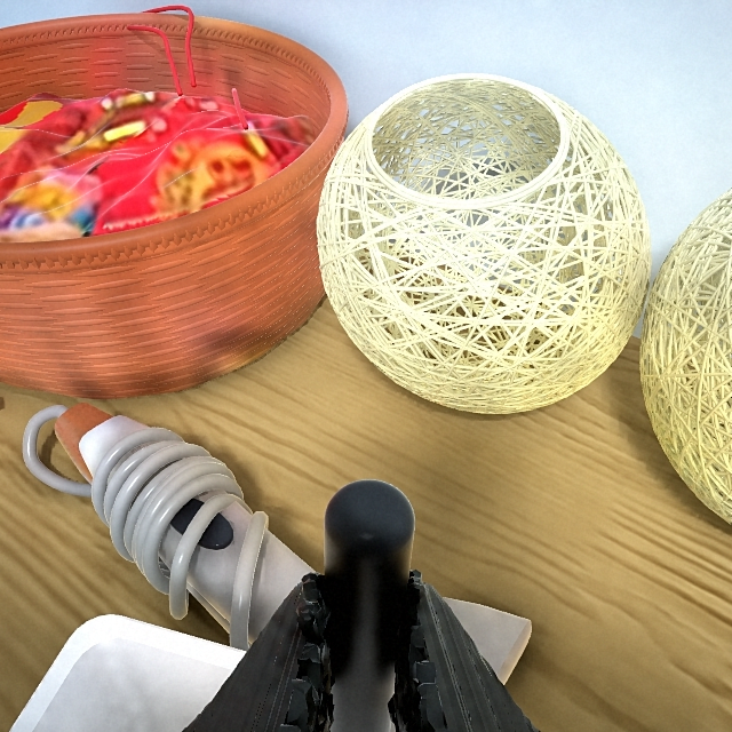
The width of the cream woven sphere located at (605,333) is 127 mm.
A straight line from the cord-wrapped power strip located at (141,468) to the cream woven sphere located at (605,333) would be 169 mm long.
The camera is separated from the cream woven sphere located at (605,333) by 272 mm.
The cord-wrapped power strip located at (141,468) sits 252 mm from the camera.
